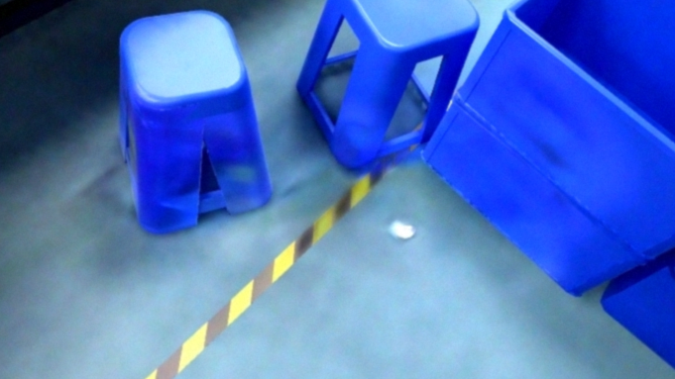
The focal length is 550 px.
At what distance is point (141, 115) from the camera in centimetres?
108.3

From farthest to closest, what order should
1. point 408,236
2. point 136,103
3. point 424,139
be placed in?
point 424,139, point 408,236, point 136,103

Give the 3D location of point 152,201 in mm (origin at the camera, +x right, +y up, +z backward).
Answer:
(-435, -27, -1292)

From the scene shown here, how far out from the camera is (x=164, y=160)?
1.18 metres

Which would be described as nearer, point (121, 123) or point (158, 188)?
point (158, 188)

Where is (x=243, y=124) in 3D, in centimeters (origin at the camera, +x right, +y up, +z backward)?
(-20.4, 14.2, -118.7)

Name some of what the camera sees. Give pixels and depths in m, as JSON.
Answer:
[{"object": "blue stool", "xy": [179, 62], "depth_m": 1.098}]

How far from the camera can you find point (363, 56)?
50.59 inches

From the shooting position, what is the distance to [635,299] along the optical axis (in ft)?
4.52

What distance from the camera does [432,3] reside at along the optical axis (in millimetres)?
1292

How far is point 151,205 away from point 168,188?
0.270ft

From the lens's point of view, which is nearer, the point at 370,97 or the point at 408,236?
the point at 370,97

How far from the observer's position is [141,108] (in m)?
1.07

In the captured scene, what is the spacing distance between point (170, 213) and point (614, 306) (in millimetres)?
1174

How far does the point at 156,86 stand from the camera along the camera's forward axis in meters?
1.06

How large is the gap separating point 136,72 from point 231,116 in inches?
7.89

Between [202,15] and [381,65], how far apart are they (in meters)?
0.40

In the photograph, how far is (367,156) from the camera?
1554 mm
